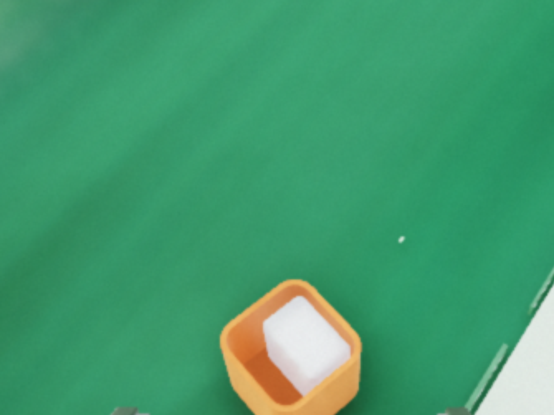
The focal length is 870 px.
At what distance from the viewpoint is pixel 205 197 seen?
0.32m

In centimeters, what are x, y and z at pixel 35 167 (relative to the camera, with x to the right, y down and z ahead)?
(-9.0, -1.5, 33.0)

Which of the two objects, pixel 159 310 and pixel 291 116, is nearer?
pixel 159 310

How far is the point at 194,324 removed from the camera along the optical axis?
0.29 meters

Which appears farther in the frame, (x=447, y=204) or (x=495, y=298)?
(x=447, y=204)

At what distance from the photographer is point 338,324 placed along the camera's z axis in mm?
254

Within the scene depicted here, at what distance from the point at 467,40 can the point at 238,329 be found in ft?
0.55

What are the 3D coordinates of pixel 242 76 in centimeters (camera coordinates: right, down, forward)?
(-1.4, -5.2, 34.8)

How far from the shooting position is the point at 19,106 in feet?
1.14

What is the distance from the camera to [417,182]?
316 mm

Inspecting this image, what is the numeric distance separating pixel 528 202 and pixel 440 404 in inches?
3.28

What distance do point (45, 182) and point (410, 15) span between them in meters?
0.16

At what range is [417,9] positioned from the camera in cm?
36.2

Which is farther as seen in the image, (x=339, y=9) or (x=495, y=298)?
(x=339, y=9)

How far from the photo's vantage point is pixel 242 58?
1.157ft

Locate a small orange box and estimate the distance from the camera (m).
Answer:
[311,346], 0.252 m

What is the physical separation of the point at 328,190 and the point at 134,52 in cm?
10.5

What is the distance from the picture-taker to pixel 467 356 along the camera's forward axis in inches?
11.01
